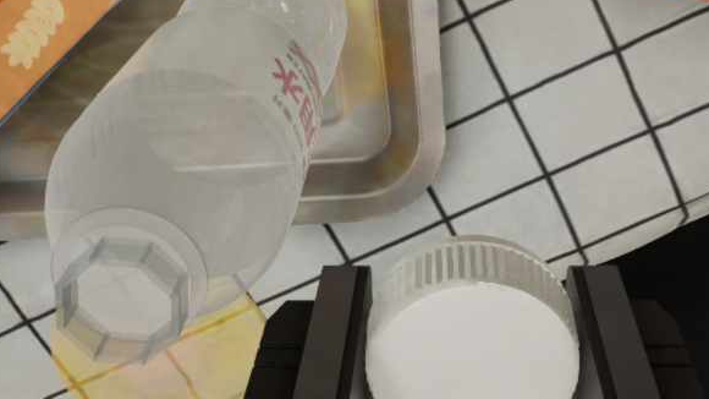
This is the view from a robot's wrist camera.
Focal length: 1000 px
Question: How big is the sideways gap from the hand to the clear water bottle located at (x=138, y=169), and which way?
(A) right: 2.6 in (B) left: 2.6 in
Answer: (B) left: 2.6 in

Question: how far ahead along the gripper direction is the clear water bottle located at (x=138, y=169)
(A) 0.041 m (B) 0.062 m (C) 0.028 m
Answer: (B) 0.062 m

